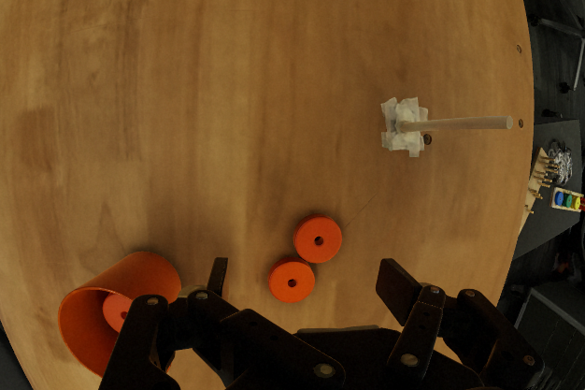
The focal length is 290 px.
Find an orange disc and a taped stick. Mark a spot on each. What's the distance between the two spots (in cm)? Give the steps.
Orange disc: at (321, 247), depth ≈ 21.4 cm
Taped stick: at (398, 133), depth ≈ 19.6 cm
Offset in the image plane ≈ 10.6 cm
Depth offset = 21.4 - 19.6 = 1.8 cm
Straight-line distance = √(offset in the image plane² + depth offset²) = √(10.6² + 1.8²) = 10.8 cm
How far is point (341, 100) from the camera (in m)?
0.191
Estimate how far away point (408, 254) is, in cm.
22.8
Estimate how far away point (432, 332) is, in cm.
7.6
